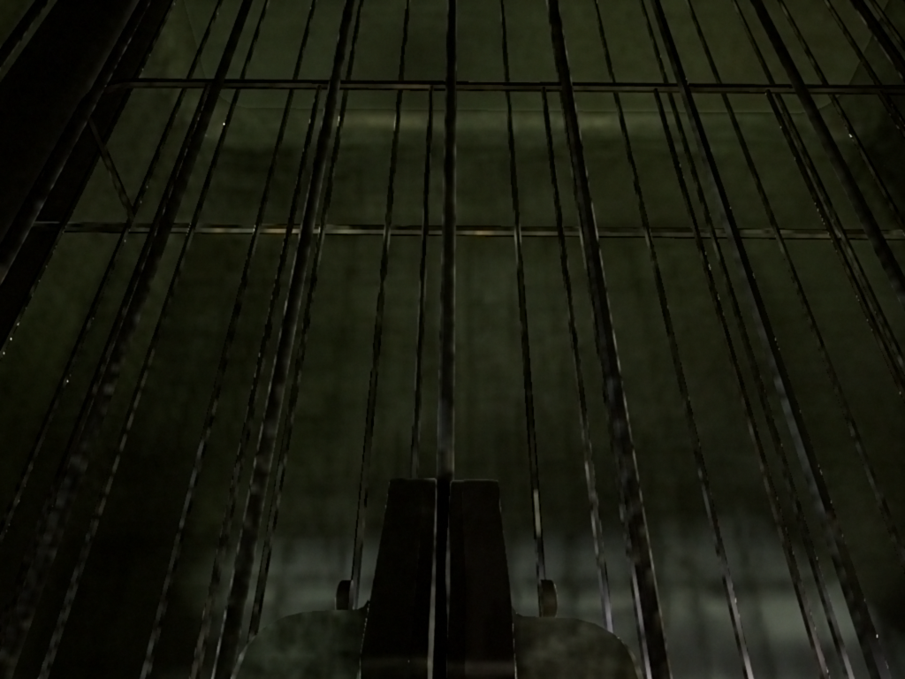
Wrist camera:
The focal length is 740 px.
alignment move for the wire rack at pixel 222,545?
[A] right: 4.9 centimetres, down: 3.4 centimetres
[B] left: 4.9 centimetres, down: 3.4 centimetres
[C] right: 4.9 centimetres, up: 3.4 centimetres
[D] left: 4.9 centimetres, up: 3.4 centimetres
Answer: B
